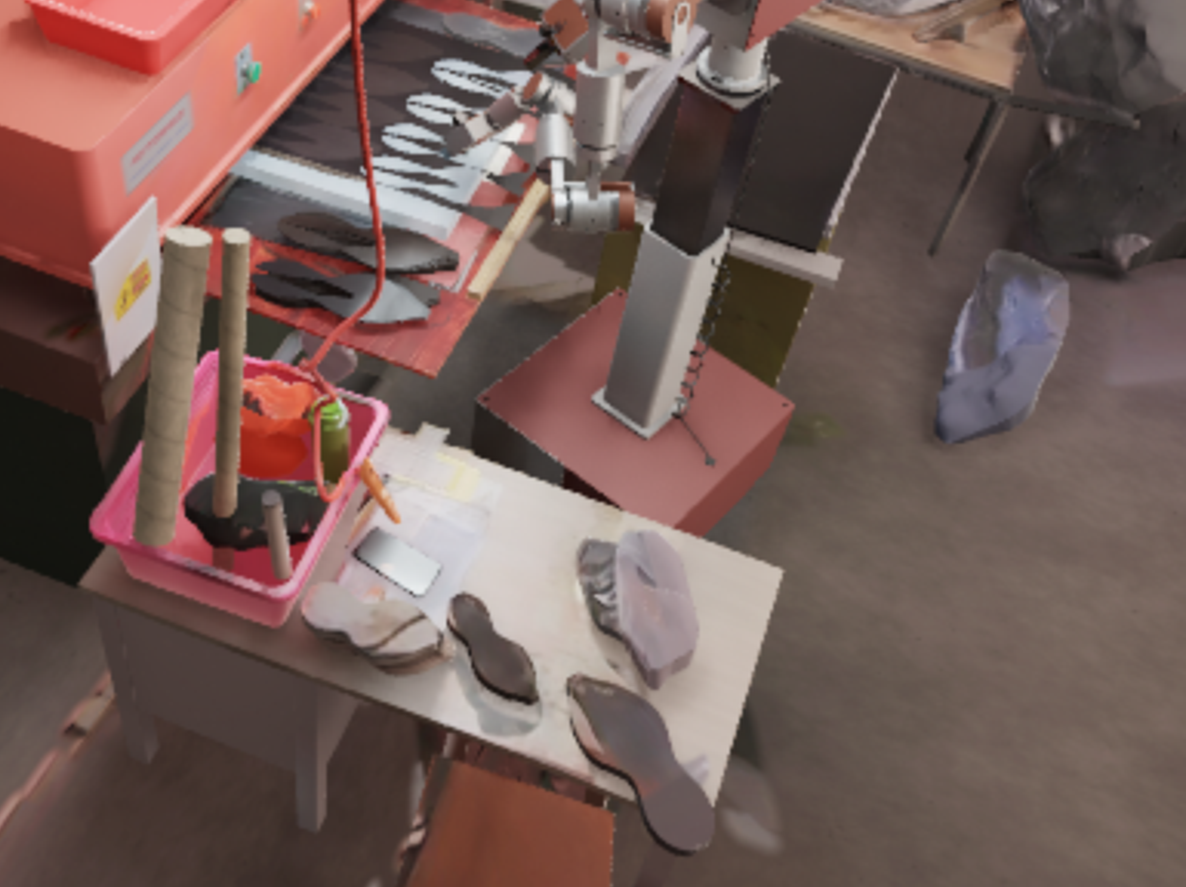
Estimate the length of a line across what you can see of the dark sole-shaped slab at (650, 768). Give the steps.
Physical span: about 35.8 cm
Endpoints: (573, 674), (708, 840)
Apparent span = sqrt((708 - 573)^2 + (840 - 674)^2) = 214 px
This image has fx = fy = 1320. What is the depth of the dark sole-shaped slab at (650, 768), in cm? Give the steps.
Depth = focal length * physical span / apparent span = 1320 * 35.8 / 214 = 220.8 cm
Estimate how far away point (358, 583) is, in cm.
238.3
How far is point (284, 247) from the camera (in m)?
2.62
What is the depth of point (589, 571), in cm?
240.7
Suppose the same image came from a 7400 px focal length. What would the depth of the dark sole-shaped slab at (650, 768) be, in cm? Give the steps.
Depth = focal length * physical span / apparent span = 7400 * 35.8 / 214 = 1237.9 cm
